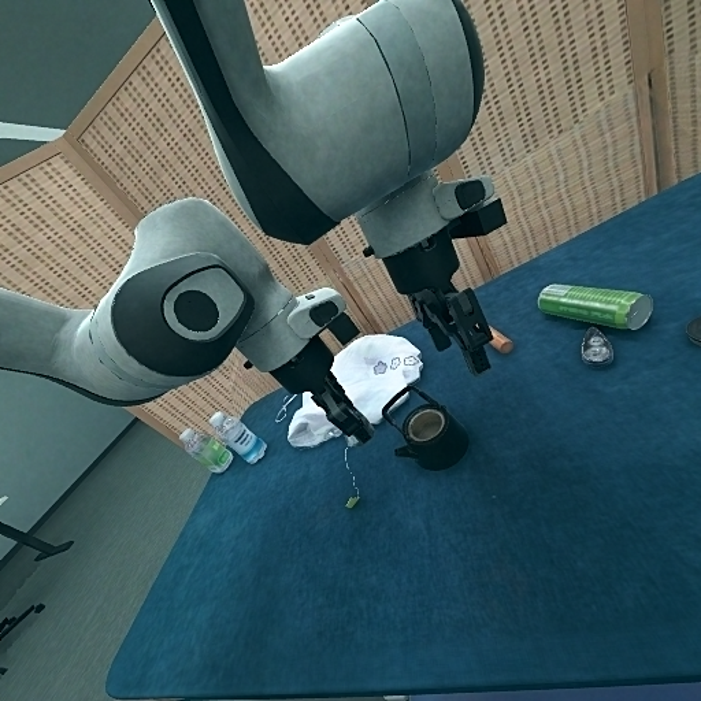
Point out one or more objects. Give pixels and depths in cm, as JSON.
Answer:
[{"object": "green can", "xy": [619, 304], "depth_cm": 41.9}, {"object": "clear bottle", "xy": [243, 441], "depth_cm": 70.7}, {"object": "black kettle", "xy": [425, 434], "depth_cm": 49.7}]

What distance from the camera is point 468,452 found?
0.433 meters

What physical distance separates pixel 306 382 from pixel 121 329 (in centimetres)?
18.2

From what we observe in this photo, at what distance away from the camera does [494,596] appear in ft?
0.977

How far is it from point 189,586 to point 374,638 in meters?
0.414

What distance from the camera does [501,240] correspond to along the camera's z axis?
0.997 meters

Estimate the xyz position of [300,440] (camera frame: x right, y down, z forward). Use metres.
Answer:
(-0.117, 0.209, 0.674)

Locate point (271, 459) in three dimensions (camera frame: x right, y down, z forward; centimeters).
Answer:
(-19.4, 26.8, 71.0)

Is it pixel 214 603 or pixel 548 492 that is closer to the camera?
pixel 548 492

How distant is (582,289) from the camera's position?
476 mm

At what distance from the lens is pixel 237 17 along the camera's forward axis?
0.386 ft

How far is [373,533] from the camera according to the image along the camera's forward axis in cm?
42.2

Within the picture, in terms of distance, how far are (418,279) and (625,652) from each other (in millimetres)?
354

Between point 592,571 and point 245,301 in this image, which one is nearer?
point 245,301

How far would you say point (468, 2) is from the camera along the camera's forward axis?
71.5 cm

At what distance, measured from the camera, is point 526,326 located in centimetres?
56.4

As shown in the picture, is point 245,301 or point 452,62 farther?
point 245,301

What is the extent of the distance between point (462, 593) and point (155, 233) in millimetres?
464
